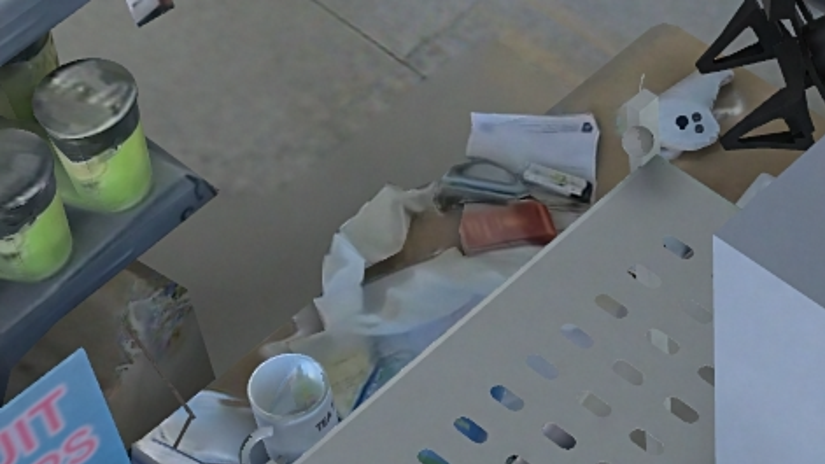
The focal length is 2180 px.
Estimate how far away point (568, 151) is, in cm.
231.4
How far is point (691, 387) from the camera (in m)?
1.226
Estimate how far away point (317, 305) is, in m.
2.177
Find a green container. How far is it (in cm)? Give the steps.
Pixel: (90, 125)
Edges: (67, 63), (134, 197)
Apparent span = √((134 - 67)² + (197 - 63)²) = 150 px
Physical span ≈ 14.2 cm
Depth = focal length × physical span / apparent span = 2180 × 14.2 / 150 = 206.4 cm
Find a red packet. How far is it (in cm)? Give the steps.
Pixel: (487, 228)
Edges: (459, 232), (553, 225)
Apparent span = √((553 - 459)² + (232 - 225)²) = 94 px
Physical span ≈ 9.9 cm
Depth = focal length × physical span / apparent span = 2180 × 9.9 / 94 = 229.6 cm
